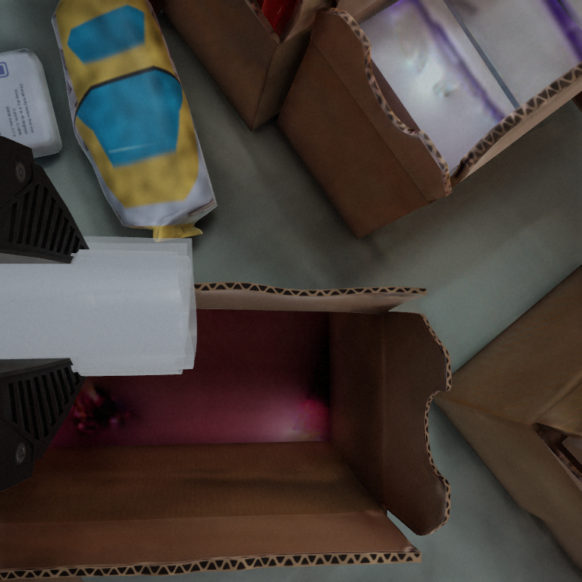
Query: Checking: how far is the carton at (342, 95) from my camera right now? A rough figure will do.
Result: 32 cm
Query: To line the hand up with the carton at (342, 95), how far left or right, and how far up or down? A rough figure will do.
Result: 10 cm to the right, then 11 cm up
